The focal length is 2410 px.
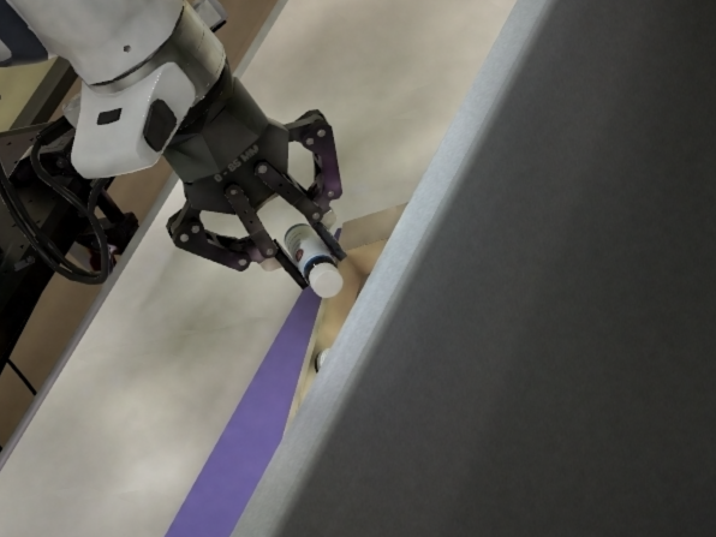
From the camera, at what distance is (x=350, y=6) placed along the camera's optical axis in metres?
2.110

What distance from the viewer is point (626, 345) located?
3.795 ft

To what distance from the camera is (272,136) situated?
64.32 inches

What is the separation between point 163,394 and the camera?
1834 millimetres

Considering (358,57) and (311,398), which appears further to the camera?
(358,57)

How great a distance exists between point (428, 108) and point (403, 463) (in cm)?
92.5

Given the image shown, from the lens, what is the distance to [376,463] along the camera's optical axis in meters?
1.008

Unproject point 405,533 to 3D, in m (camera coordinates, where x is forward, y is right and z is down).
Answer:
(1.019, 0.020, 0.112)

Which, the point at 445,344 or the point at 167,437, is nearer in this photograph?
the point at 445,344

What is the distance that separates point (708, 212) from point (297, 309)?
63.6cm

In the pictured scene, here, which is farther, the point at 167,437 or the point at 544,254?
the point at 167,437

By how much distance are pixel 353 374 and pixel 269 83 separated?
1108mm

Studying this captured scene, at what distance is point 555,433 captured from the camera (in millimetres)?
1107

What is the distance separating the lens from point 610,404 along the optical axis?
3.750 ft

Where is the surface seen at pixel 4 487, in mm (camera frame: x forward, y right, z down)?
(1862, -273, 169)

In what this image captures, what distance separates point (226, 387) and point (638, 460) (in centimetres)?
67.9

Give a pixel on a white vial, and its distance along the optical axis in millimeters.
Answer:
[299, 238], 1703 millimeters

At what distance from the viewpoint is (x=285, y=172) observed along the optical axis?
1.653m
